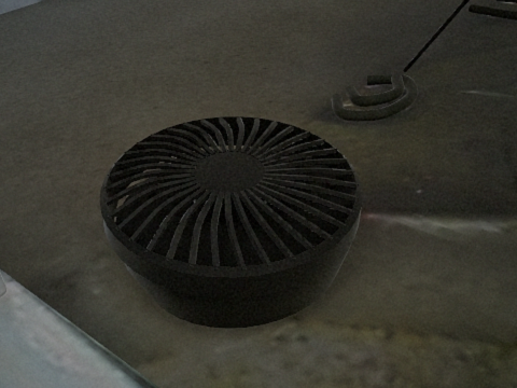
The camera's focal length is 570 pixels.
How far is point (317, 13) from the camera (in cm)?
110.0
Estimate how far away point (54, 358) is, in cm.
38.1
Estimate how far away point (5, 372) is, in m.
0.38
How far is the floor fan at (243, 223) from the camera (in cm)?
41.6
